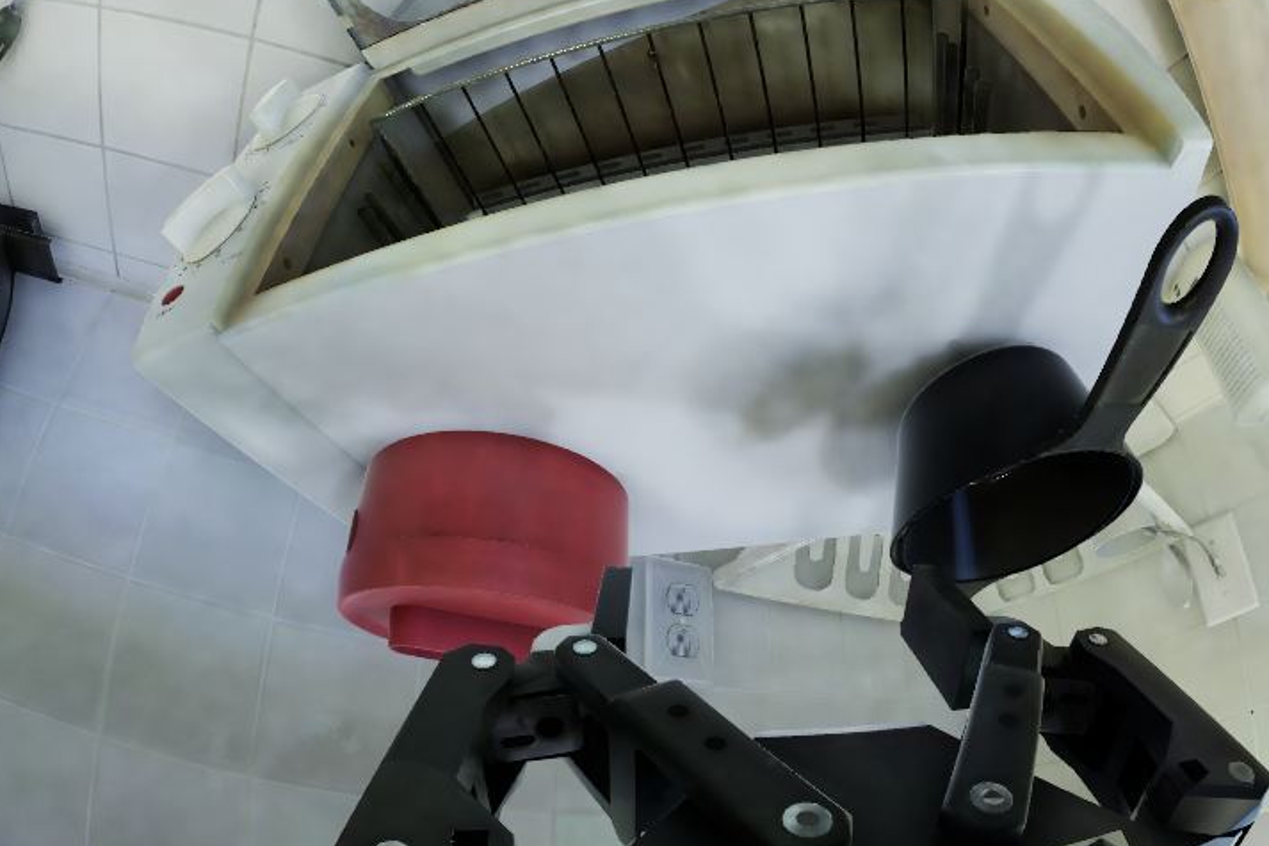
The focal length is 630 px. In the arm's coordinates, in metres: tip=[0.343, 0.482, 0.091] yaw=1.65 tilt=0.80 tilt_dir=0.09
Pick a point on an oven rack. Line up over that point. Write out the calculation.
Oven rack: at (638, 32)
Going straight down, the gripper lands at: (753, 389)
Error right in the image: about -0.038 m
Error up in the image: about 0.062 m
Image right, in the arm's axes = (cos(yaw), sin(yaw)) = (cos(1.65), sin(1.65)) = (-0.079, 0.997)
Image up, in the arm's axes = (-sin(yaw), cos(yaw)) = (-0.997, -0.079)
Move = error right * image right + error up * image up = -0.038 * (-0.079, 0.997) + 0.062 * (-0.997, -0.079) = (-0.059, -0.043) m
Target = tip + move = (0.343, 0.482) + (-0.059, -0.043) = (0.284, 0.439) m
Distance to move = sqrt((-0.059)^2 + (-0.043)^2) = 0.073 m
Lined up to begin with (within 0.02 m)? 0.073 >= 0.02, so no
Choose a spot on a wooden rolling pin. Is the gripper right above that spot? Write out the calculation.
Wooden rolling pin: at (1264, 209)
Going straight down, the gripper lands at: (753, 389)
Error right in the image: about 0.366 m
Error up in the image: about 0.028 m
Image right, in the arm's axes = (cos(yaw), sin(yaw)) = (cos(1.65), sin(1.65)) = (-0.079, 0.997)
Image up, in the arm's axes = (-sin(yaw), cos(yaw)) = (-0.997, -0.079)
Move = error right * image right + error up * image up = 0.366 * (-0.079, 0.997) + 0.028 * (-0.997, -0.079) = (-0.057, 0.363) m
Target = tip + move = (0.343, 0.482) + (-0.057, 0.363) = (0.286, 0.845) m
Distance to move = sqrt((-0.057)^2 + 0.363^2) = 0.367 m
Lined up (within 0.02 m)? 0.367 >= 0.02, so no
